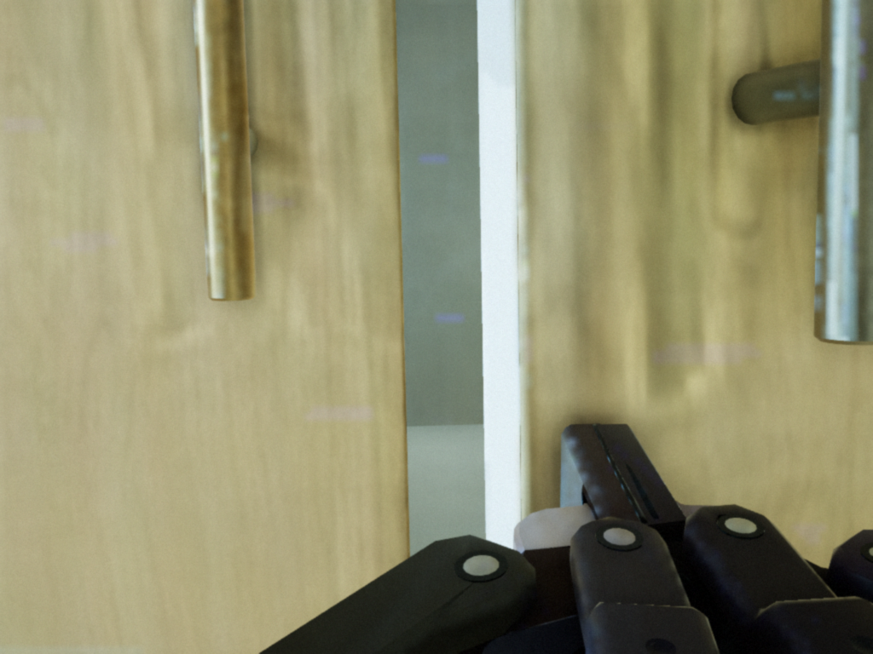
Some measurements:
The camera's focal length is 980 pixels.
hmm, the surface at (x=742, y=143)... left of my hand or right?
right

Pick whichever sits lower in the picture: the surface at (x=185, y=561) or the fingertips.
the surface at (x=185, y=561)

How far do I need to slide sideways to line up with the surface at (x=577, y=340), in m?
0.003 left

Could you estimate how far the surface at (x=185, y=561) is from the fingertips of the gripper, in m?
0.157

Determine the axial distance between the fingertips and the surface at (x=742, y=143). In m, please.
0.022

